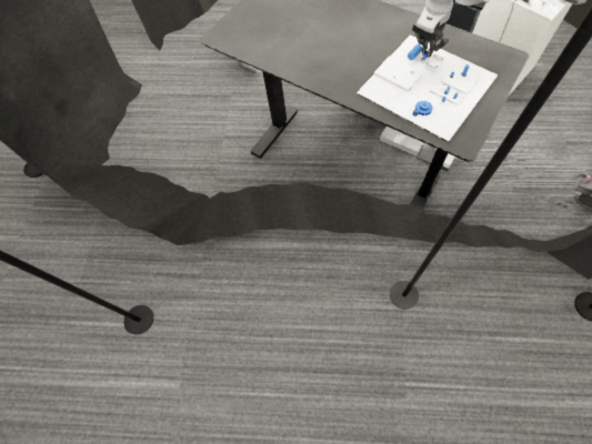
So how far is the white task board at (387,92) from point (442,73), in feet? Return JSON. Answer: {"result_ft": 0.8}
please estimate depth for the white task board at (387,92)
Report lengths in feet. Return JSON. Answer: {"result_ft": 4.6}
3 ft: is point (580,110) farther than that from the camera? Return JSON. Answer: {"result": true}
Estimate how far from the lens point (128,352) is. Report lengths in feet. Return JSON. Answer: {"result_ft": 6.0}
